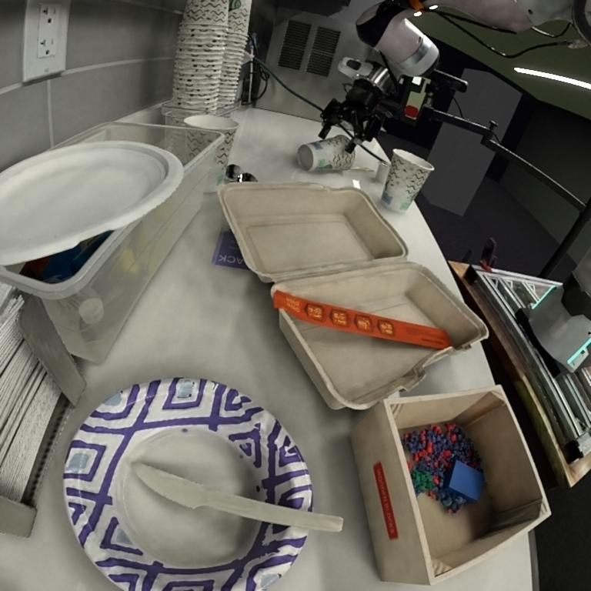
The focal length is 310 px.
Ranking the blue block @ (465, 476) and the surface at (520, 425) by depth, the farther comes out as the surface at (520, 425).
Ranking the surface at (496, 506) and the paper cup @ (308, 155) by depth, the farther comes out as the paper cup @ (308, 155).
Ranking the surface at (327, 408) and the surface at (204, 200) by depth, the farther comes out as the surface at (204, 200).
Ranking the white paper plate @ (78, 208) and the surface at (278, 99) by depth, the farther comes out as the surface at (278, 99).
Ranking the surface at (508, 57) and the surface at (313, 369) by depth, the farther comes out as the surface at (508, 57).
